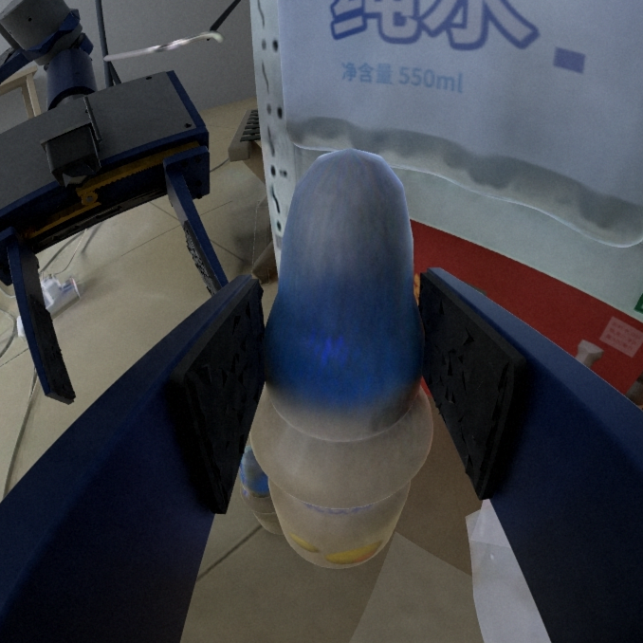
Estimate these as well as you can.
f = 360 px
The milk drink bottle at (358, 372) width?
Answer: The milk drink bottle at (358, 372): about 0.035 metres.
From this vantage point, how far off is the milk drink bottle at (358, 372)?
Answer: Approximately 0.069 metres.
